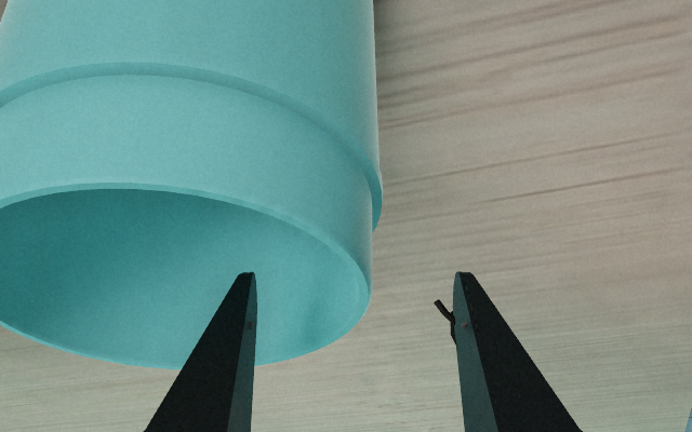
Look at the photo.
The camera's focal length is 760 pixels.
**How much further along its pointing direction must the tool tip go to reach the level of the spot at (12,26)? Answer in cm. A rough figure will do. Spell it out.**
one centimetre

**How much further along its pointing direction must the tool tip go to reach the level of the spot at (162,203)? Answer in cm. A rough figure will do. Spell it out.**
three centimetres

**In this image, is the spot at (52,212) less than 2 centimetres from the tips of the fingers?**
nope

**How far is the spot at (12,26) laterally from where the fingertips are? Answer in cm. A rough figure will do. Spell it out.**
left by four centimetres

